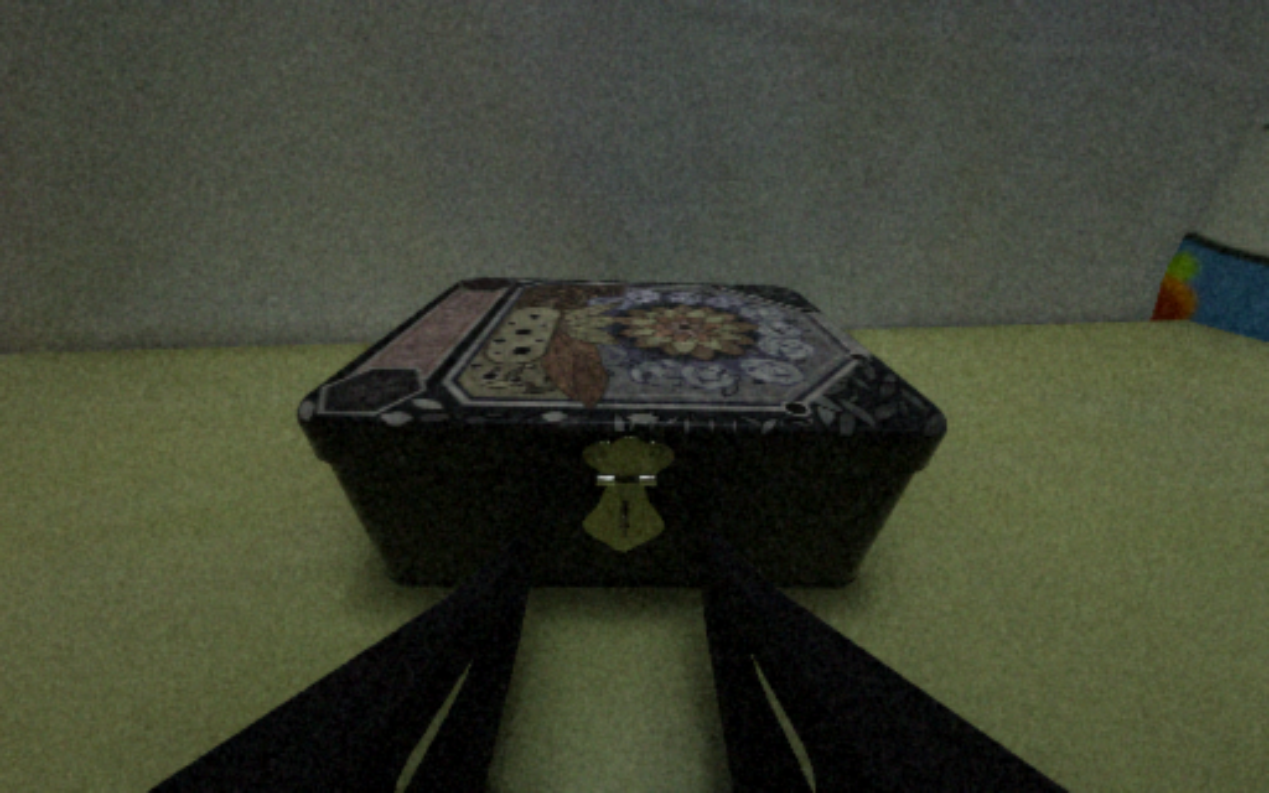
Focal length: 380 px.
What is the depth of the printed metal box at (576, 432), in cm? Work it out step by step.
Physical size ≈ 15.7 cm
Endpoints: (302, 431), (946, 435)
Apparent size = √((946 − 302)² + (435 − 431)²) = 644 px
Distance = focal length × physical size ÷ apparent size = 380 × 15.7 ÷ 644 = 9.3 cm
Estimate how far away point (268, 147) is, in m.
0.223
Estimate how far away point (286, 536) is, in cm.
14.2
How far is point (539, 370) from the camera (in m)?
0.113
